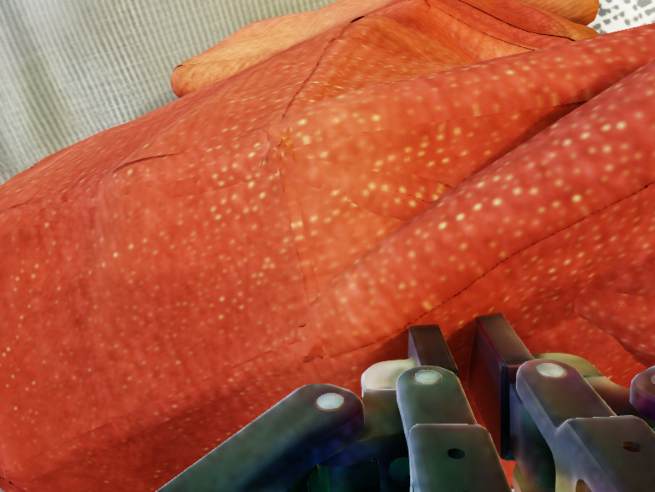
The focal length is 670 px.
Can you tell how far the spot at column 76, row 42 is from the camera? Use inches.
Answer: 22.2 inches
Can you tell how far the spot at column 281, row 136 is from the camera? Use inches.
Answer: 6.3 inches
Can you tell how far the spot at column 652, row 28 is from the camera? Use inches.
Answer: 6.4 inches
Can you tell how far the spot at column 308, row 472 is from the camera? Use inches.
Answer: 4.9 inches
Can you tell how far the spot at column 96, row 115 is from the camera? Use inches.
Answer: 23.1 inches
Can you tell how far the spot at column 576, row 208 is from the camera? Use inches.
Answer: 5.5 inches
